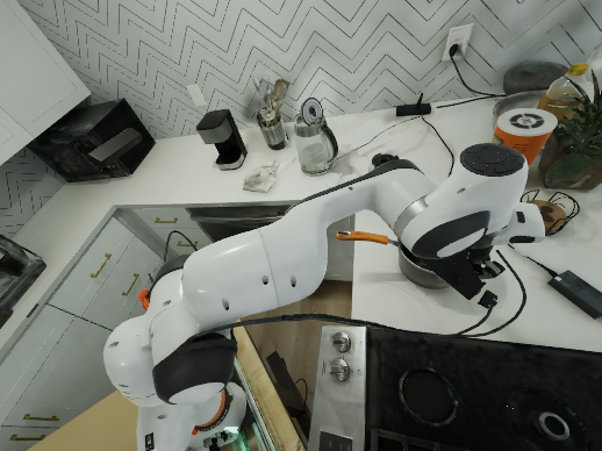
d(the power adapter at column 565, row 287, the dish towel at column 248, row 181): 1098 mm
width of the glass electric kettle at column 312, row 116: 155 mm
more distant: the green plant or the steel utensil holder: The steel utensil holder
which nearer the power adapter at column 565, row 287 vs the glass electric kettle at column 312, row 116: The power adapter
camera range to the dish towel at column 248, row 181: 1221 mm
